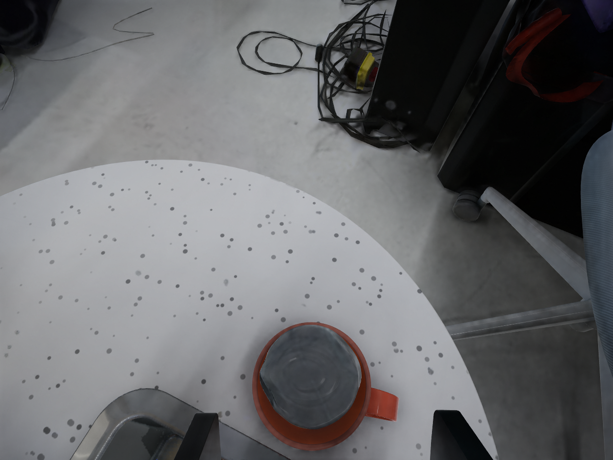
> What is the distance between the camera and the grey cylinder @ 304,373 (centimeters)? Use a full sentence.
By my estimate, the grey cylinder @ 304,373 is 15.9 centimeters from the camera.
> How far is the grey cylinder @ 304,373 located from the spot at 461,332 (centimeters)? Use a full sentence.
Measured point to point, the grey cylinder @ 304,373 and the spot at 461,332 are 59.6 centimeters apart.
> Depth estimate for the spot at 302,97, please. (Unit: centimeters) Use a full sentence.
The range from the camera to the spot at 302,97 is 111.4 centimeters.
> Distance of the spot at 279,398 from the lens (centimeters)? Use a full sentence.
The photo places the spot at 279,398 at a depth of 15.4 centimeters.
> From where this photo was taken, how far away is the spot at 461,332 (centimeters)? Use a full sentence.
The camera's distance to the spot at 461,332 comes out to 66.9 centimeters.
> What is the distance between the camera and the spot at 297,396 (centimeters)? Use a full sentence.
The range from the camera to the spot at 297,396 is 15.5 centimeters.
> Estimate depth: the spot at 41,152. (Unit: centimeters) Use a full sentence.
In camera coordinates, the spot at 41,152 has a depth of 100.2 centimeters.
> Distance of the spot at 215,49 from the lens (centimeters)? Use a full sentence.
From the viewpoint of this photo, the spot at 215,49 is 121.1 centimeters away.
